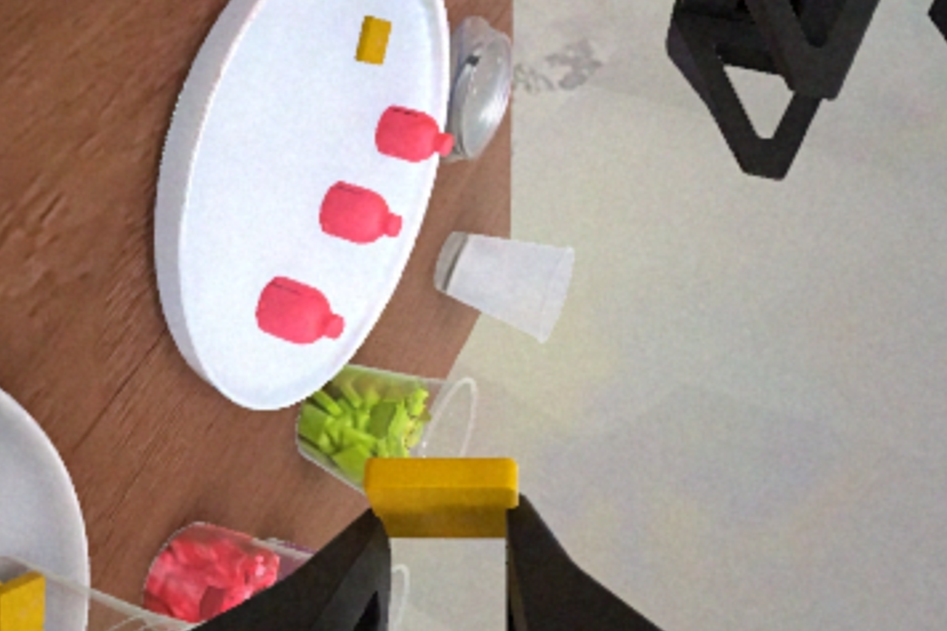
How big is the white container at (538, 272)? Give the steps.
True span ~ 11.1 cm
Edges: (436, 265), (566, 298)
Span in pixels = sqrt((566 - 436)**2 + (298 - 265)**2) = 134 px
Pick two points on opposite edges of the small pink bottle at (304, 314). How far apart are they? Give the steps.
True span ~ 4.1 cm
Edges: (258, 299), (342, 327)
Span in pixels = sqrt((342 - 258)**2 + (327 - 299)**2) = 89 px
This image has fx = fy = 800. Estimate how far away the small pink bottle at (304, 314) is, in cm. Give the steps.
Distance = focal length * true span / span in pixels = 800 * 4.1 / 89 = 36.9 cm
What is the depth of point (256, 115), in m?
0.309
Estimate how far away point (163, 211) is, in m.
0.272
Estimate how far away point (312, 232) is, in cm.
38.5
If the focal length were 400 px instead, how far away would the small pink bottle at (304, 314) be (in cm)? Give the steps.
Distance = focal length * true span / span in pixels = 400 * 4.1 / 89 = 18.4 cm
